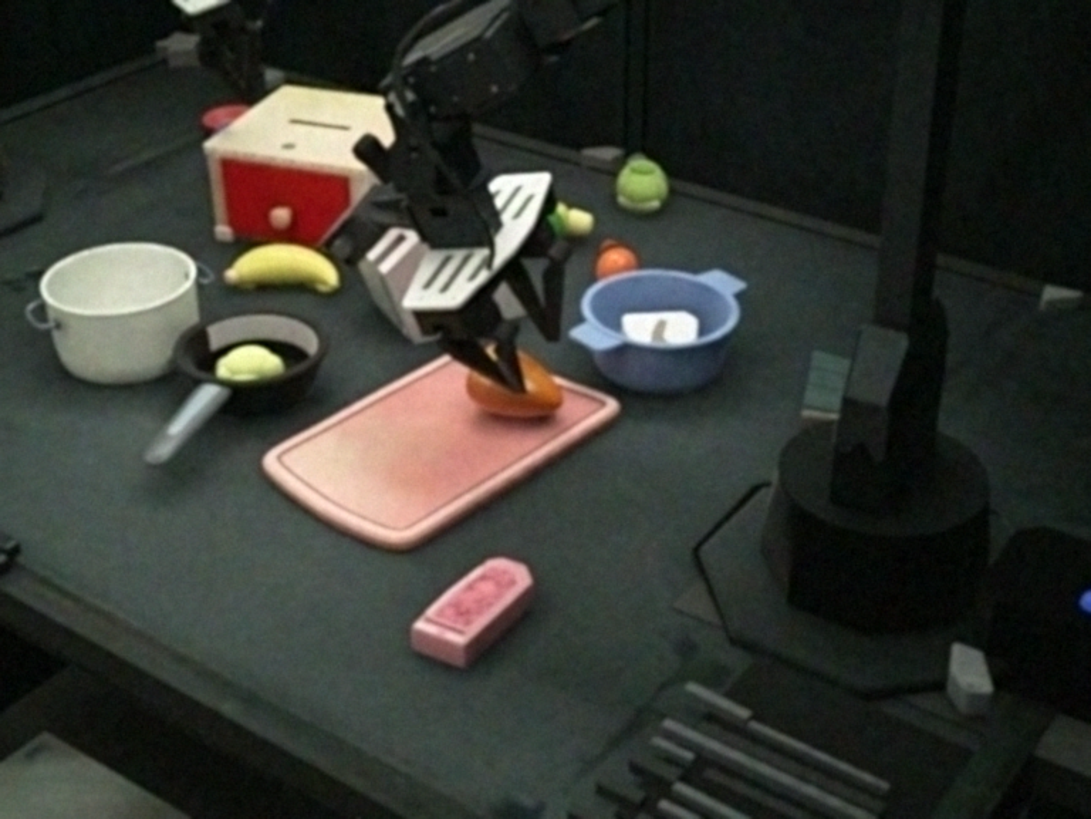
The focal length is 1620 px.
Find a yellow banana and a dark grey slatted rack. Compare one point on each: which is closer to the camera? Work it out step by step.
Yellow banana: at (287, 259), depth ≈ 131.0 cm
Dark grey slatted rack: at (712, 740), depth ≈ 86.1 cm
Depths: 86.1 < 131.0
Answer: dark grey slatted rack
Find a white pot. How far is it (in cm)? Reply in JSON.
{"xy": [104, 329], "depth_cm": 116.2}
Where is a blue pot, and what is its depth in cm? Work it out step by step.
Pixel: (603, 300)
Edge pixels: (570, 332), (729, 332)
Apparent span = 729 - 570 = 159 px
True span ≈ 11.4 cm
Distance = focal length × true span / apparent span = 1620 × 11.4 / 159 = 116.2 cm
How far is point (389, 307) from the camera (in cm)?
125.3
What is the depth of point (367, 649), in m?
0.943
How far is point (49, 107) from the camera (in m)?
1.657
